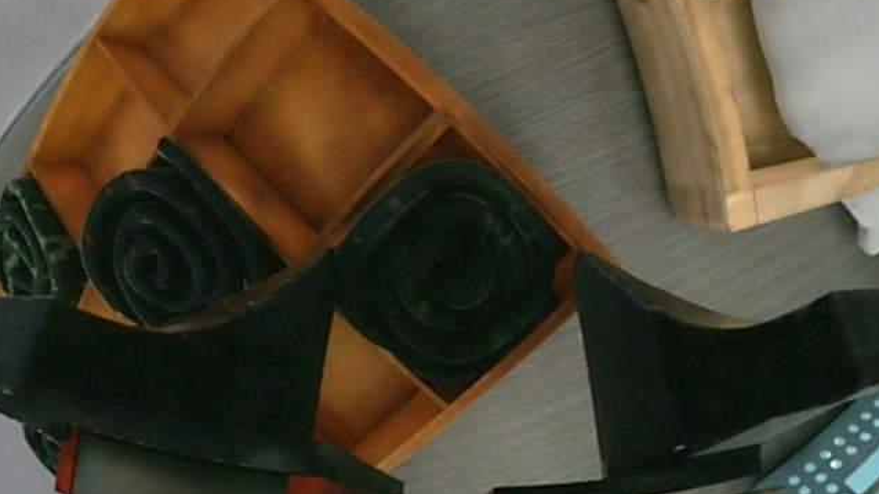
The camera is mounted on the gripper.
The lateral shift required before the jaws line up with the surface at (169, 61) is 0.158 metres left.
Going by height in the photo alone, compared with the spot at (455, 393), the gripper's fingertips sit higher.
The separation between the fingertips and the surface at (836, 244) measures 0.251 metres.
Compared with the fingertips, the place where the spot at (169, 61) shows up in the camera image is higher.
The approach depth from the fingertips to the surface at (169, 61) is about 0.109 metres.
